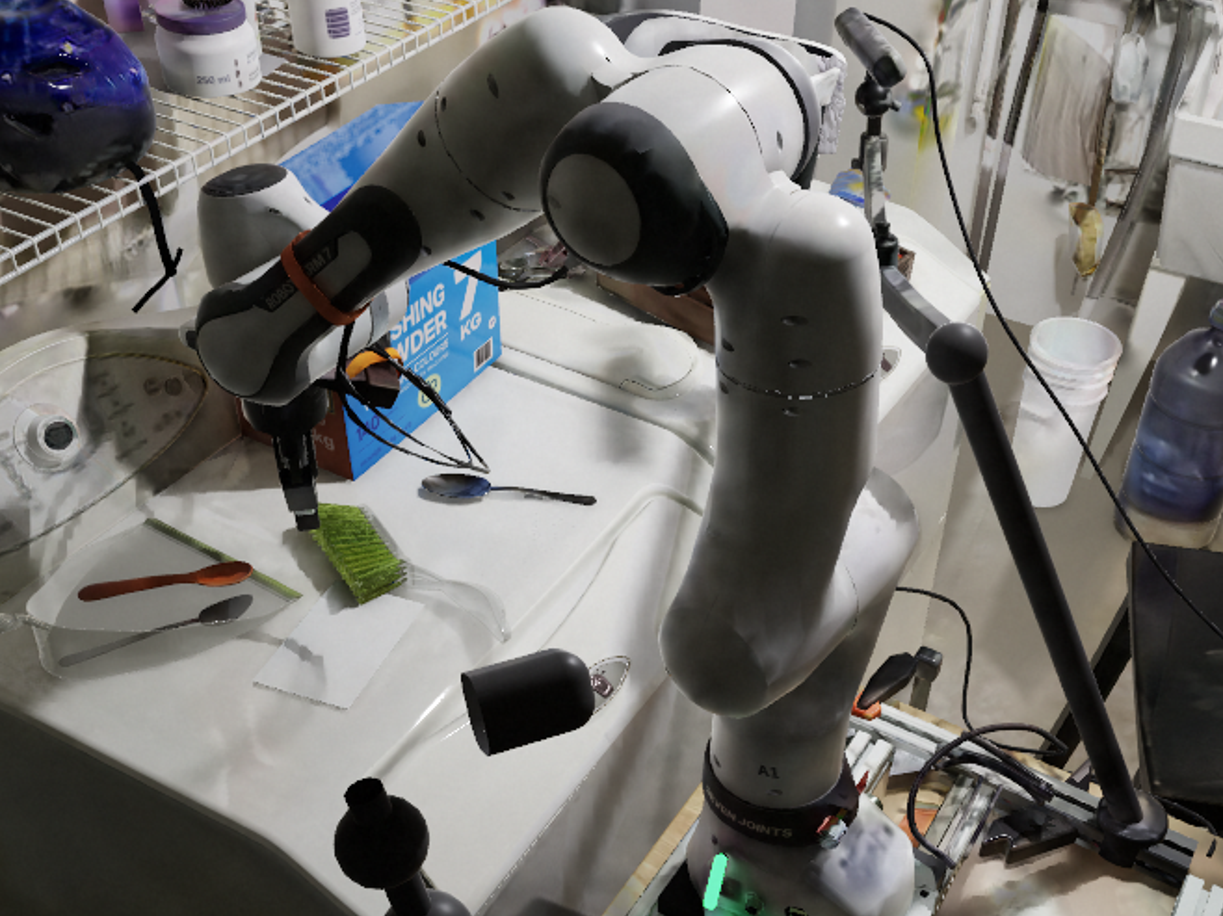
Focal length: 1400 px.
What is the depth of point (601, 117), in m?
0.805
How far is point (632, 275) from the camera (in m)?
0.839
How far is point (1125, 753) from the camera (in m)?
2.491
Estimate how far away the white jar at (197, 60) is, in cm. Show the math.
Real span ≈ 9.9 cm
Edge pixels: (159, 62), (257, 58)
Apparent span = sqrt((257 - 159)^2 + (62 - 58)^2) = 98 px
Depth = focal length * real span / apparent span = 1400 * 9.9 / 98 = 141.4 cm
